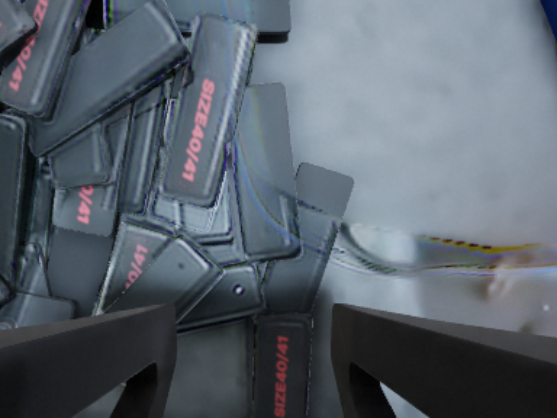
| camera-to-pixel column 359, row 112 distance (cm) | 12.9 |
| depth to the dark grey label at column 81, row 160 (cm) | 10.7 |
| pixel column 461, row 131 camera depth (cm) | 13.3 |
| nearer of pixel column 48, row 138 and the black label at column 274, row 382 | pixel column 48, row 138 |
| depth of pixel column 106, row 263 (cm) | 12.1 |
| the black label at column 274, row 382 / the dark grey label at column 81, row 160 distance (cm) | 11.4 |
